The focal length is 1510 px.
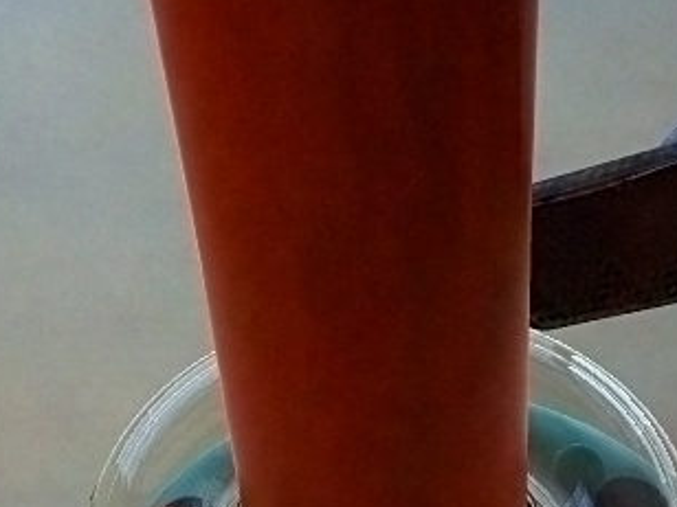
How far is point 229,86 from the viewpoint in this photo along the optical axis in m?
0.144

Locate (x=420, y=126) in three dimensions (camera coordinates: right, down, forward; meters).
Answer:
(0.008, -0.012, 0.145)

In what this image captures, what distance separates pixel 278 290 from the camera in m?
0.159

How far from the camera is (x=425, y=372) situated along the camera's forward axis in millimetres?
165

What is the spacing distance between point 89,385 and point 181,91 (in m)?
0.187

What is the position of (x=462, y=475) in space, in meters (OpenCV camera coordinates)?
(0.014, 0.026, 0.178)

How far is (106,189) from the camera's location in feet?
1.262

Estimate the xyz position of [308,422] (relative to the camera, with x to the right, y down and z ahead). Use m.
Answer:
(-0.003, 0.019, 0.170)

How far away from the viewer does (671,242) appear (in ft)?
0.707

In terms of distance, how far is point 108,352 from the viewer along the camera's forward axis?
0.336m

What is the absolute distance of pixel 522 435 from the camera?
18.7cm

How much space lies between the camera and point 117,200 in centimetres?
38.1

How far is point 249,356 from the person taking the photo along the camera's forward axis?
0.555 ft
